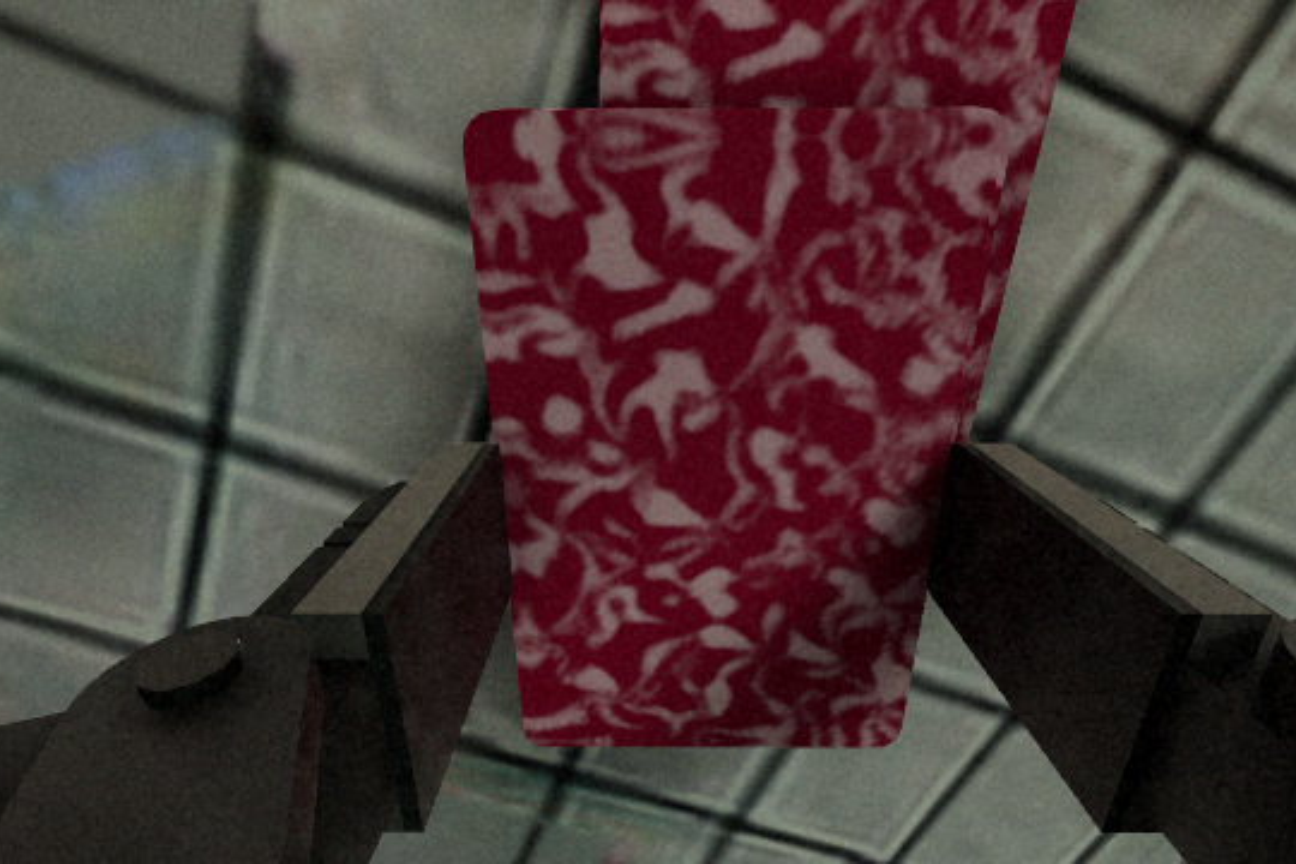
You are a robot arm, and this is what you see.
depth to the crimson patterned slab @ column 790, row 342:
7.1 centimetres.
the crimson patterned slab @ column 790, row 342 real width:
5.8 centimetres.
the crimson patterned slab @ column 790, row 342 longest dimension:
8.7 centimetres.
